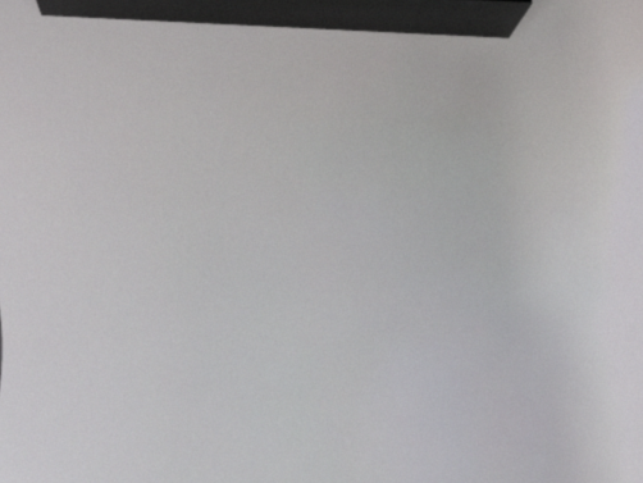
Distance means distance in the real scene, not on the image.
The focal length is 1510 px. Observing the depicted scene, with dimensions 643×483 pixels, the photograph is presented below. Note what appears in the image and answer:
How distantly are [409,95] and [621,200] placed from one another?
0.190ft

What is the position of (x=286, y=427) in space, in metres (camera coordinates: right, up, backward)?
(-0.008, -0.043, -0.354)

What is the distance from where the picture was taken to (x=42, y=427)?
0.350m

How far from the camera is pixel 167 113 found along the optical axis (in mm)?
363

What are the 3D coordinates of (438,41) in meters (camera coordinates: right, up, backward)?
(0.029, 0.049, -0.371)

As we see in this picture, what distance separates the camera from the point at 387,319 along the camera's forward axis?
359 mm

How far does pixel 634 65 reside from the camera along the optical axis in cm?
37.4

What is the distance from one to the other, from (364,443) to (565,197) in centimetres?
7.7

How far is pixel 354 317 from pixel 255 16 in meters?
0.075

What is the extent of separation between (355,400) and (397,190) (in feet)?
0.169

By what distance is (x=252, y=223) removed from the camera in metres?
0.361

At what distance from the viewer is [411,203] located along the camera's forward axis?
364 mm

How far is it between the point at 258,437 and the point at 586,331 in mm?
82

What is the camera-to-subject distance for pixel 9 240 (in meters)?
0.356

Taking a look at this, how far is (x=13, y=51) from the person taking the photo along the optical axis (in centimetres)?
36.3

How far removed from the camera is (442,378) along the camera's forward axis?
358 mm

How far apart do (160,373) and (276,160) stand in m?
0.057

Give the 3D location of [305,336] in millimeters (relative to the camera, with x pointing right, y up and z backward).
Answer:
(-4, -22, -357)
